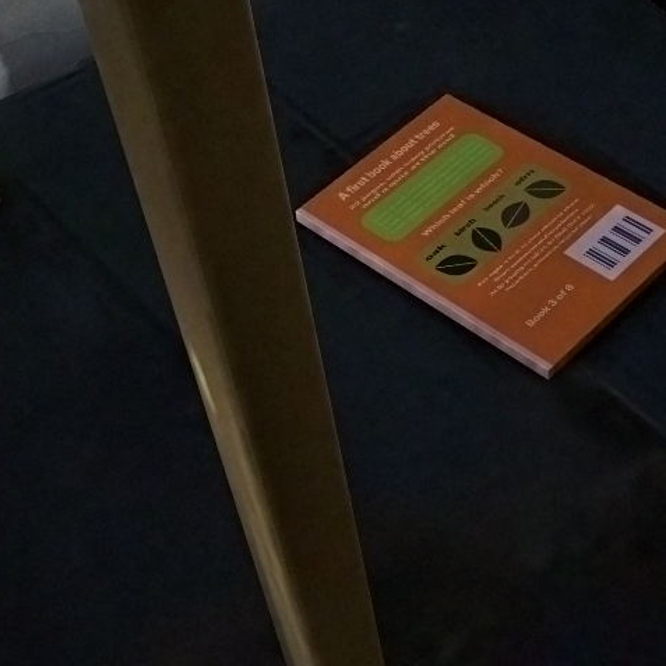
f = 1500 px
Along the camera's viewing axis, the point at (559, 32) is 98.7 centimetres out.
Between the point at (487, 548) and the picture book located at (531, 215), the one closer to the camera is the point at (487, 548).
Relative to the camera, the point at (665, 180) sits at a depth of 88.6 centimetres.
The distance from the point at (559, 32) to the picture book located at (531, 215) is 18.2 centimetres.
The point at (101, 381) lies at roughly 82.8 centimetres from the camera.
